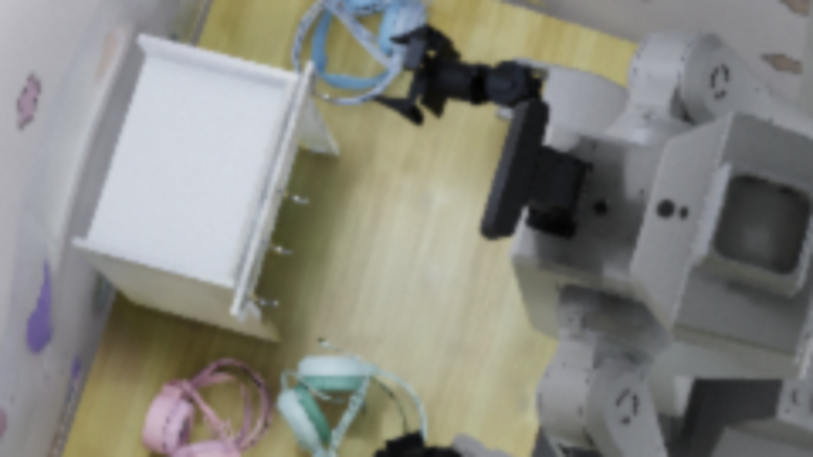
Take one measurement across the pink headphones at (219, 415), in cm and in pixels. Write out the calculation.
Physical span ≈ 18.5 cm
Opposite edges: (171, 456), (264, 379)
Span in the image = √((264 - 171)² + (456 - 379)²) = 121 px
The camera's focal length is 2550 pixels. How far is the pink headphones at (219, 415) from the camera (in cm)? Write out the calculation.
Depth = focal length × physical span / span in the image = 2550 × 18.5 / 121 = 389.9 cm
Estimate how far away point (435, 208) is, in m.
3.99
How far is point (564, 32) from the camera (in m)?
4.03
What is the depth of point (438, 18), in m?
4.05
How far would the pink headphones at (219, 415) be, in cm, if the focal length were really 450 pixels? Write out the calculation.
Depth = focal length × physical span / span in the image = 450 × 18.5 / 121 = 68.8 cm
